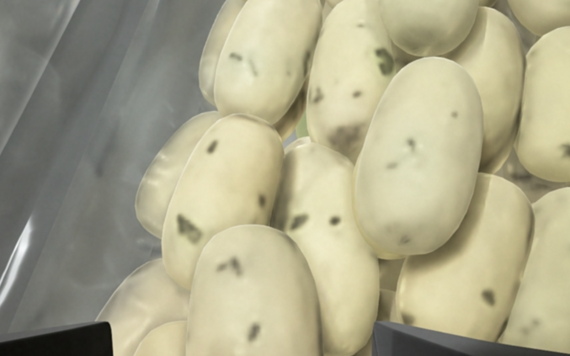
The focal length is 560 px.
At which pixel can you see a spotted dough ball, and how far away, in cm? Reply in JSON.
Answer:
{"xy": [265, 302], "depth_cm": 12.0}

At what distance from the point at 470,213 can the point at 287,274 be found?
0.185 ft

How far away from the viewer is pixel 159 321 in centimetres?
16.4

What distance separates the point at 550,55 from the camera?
0.591 feet

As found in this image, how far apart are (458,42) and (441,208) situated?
6.1cm

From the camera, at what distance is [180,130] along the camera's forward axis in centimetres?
19.8

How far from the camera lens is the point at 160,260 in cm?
17.8

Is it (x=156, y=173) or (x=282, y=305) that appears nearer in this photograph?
(x=282, y=305)

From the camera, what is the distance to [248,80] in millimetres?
178

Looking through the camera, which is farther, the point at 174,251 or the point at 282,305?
the point at 174,251

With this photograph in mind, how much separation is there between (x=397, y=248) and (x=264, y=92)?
0.230 ft

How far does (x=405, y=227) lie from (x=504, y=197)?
4.1 centimetres

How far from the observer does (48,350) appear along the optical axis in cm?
6.6

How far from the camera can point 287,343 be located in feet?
0.39

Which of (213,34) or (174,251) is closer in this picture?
(174,251)

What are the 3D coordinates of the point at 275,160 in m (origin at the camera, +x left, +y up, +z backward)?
(0.003, 0.005, -0.170)

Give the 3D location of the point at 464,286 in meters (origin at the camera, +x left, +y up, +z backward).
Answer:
(-0.045, -0.027, -0.140)

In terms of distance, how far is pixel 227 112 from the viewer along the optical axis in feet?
0.60
